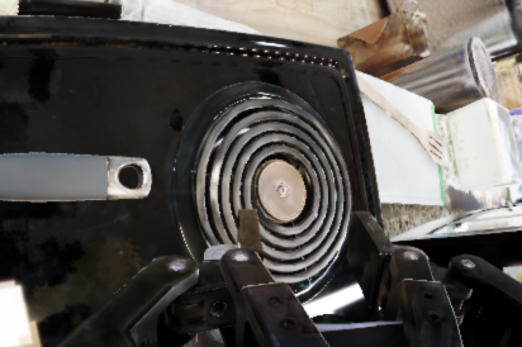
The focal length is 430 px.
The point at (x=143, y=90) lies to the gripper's left.
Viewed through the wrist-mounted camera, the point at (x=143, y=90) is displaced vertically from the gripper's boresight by 1.2 in up.
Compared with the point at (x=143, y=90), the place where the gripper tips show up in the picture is lower.
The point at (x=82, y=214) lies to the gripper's left.
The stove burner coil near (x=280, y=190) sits 10.1 in from the gripper's fingertips.
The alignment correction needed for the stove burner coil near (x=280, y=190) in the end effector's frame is 0.9 in right and 2.8 in down.
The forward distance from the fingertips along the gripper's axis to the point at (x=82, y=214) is 5.6 in.
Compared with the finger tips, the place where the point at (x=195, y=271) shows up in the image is lower.
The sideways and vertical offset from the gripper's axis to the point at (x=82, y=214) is 5.6 in left and 2.3 in down.
